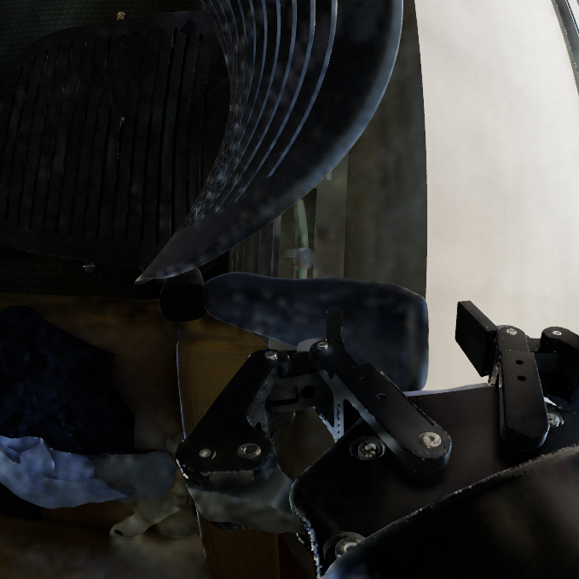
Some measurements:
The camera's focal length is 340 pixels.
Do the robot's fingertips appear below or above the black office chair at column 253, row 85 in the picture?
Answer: In the picture, the robot's fingertips are below the black office chair at column 253, row 85.
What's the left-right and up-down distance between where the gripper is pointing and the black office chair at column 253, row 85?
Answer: It needs 11.5 cm left and 17.1 cm up.
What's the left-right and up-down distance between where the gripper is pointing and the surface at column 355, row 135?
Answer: It needs 2.0 cm left and 9.5 cm up.
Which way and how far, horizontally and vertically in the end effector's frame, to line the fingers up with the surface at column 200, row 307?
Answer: Move the gripper 17.5 cm left and 6.1 cm down.
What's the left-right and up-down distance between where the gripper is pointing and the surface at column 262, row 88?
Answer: It needs 10.1 cm left and 16.2 cm up.
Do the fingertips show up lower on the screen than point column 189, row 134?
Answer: Yes.
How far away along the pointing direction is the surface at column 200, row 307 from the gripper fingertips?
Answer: Still 16.7 cm.
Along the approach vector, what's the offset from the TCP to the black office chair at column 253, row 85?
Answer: About 19.3 cm along the axis.
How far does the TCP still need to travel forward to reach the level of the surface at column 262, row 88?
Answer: Around 17.1 cm forward.
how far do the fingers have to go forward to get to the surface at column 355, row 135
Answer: It's 3.6 cm.
